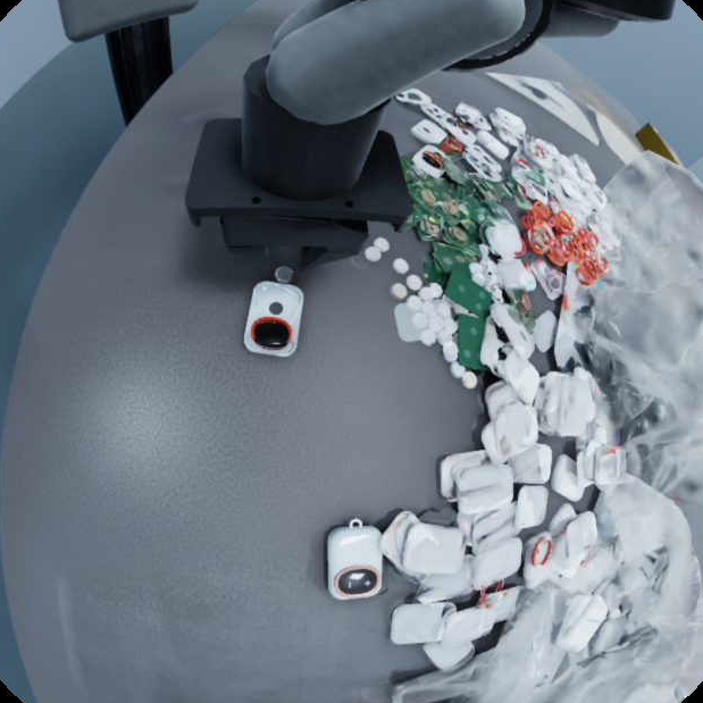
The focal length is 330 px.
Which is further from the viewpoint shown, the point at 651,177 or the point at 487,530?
the point at 651,177

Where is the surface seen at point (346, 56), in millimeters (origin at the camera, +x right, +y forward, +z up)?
(-1, 63, 78)

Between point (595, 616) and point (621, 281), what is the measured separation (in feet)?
1.302

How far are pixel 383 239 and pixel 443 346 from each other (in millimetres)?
103

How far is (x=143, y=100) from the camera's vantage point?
371 mm

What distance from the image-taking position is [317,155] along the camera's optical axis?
0.105m

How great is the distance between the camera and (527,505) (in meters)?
0.217

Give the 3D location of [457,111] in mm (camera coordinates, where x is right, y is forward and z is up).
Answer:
(145, 359, 330)

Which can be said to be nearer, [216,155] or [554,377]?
[216,155]

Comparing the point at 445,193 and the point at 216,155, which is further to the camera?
the point at 445,193

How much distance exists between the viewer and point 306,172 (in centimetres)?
11.3

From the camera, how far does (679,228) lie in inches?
11.46

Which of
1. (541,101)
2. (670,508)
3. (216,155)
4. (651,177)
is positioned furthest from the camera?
(541,101)

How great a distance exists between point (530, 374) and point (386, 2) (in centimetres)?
27.7

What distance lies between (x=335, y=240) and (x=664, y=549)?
1.479 ft

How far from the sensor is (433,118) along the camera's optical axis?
354 millimetres

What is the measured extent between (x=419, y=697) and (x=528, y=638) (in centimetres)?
9.8

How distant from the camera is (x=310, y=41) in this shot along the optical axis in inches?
2.50

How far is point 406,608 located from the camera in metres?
0.189

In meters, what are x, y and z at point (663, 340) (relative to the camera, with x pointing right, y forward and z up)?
(0.344, 0.251, 0.012)

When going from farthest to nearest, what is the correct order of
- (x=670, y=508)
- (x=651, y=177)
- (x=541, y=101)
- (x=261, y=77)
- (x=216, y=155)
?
(x=541, y=101)
(x=651, y=177)
(x=670, y=508)
(x=216, y=155)
(x=261, y=77)

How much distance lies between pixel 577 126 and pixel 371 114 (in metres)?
0.835

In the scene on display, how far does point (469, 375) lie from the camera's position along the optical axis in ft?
0.837
